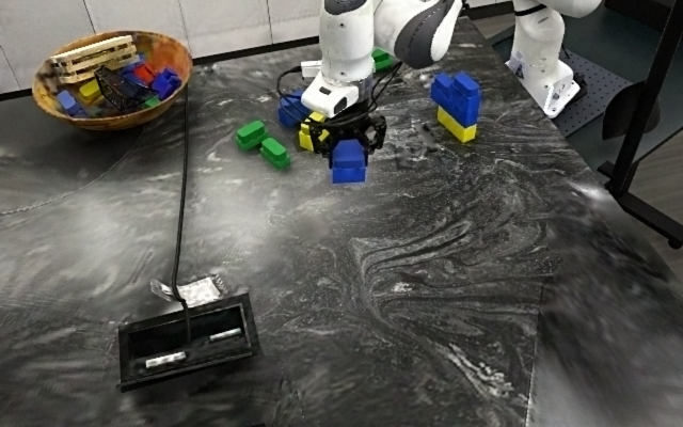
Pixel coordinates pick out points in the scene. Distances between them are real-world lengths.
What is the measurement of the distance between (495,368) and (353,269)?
29.7 centimetres

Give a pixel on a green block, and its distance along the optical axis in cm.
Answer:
(244, 137), 136.8 cm

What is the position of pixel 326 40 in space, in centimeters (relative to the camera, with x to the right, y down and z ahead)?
(-2.4, -27.2, 102.6)

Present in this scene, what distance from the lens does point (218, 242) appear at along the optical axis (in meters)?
1.22

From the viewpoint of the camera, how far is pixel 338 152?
123.6cm

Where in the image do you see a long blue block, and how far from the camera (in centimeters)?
(443,100), 138.9 centimeters

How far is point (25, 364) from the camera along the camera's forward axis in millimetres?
1051

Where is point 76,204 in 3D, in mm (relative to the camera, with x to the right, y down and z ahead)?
(-525, -18, 1295)

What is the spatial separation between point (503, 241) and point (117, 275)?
697 mm

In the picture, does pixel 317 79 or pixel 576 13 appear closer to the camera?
pixel 317 79

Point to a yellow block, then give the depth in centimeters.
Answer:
(464,132), 136.4 centimeters

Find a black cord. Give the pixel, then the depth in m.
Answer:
(181,209), 1.245 m

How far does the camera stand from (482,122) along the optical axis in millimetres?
1430

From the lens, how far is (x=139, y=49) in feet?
5.12

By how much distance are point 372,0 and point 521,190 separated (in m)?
0.49

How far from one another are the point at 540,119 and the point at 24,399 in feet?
3.71

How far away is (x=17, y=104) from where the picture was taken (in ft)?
5.01

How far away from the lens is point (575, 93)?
1.68 meters

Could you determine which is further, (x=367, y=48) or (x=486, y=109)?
(x=486, y=109)

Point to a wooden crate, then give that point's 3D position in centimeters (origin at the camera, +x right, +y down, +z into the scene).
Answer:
(68, 57), at (-58.0, -33.3, 139.2)

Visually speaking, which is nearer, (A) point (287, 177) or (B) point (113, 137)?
(A) point (287, 177)

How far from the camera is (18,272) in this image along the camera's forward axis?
1181mm
